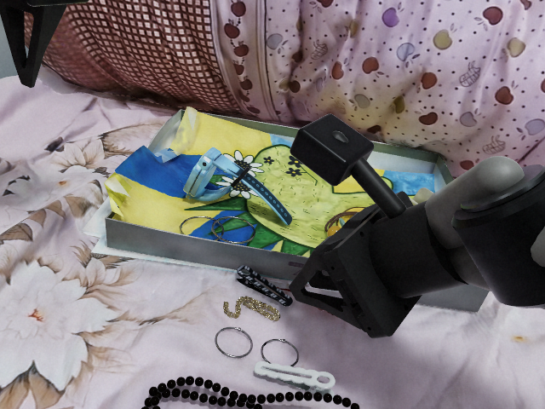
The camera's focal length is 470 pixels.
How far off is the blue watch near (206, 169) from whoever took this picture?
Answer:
~49.8 centimetres
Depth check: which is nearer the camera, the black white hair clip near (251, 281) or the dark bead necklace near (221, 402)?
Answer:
the dark bead necklace
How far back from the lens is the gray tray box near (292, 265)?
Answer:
~43.2 centimetres
